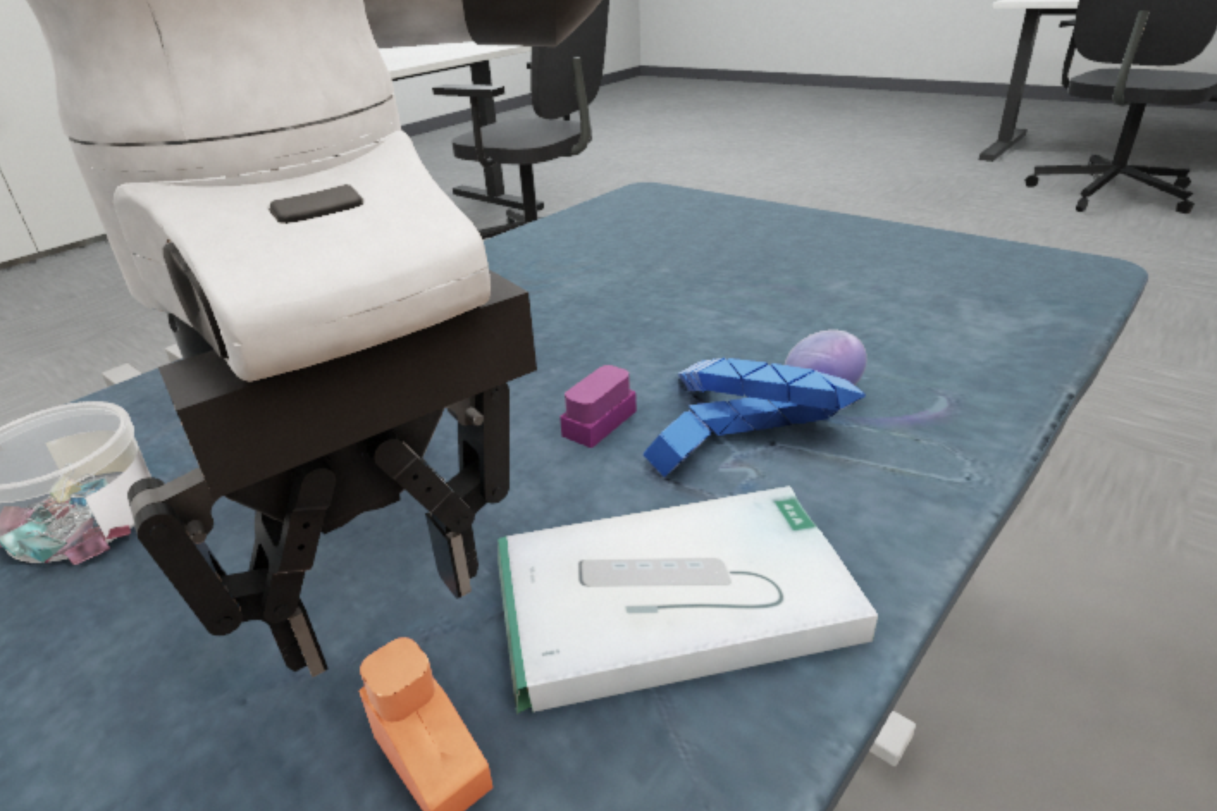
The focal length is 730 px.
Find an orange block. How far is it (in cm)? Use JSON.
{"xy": [420, 730], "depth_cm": 33.8}
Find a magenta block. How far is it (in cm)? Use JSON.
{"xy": [610, 390], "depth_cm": 57.6}
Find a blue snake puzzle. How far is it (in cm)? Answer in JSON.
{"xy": [670, 450], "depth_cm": 51.8}
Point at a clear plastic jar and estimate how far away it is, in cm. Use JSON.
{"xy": [45, 515], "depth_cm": 48.0}
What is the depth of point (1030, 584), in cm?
136.9
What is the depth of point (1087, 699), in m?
1.162
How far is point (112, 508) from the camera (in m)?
0.507
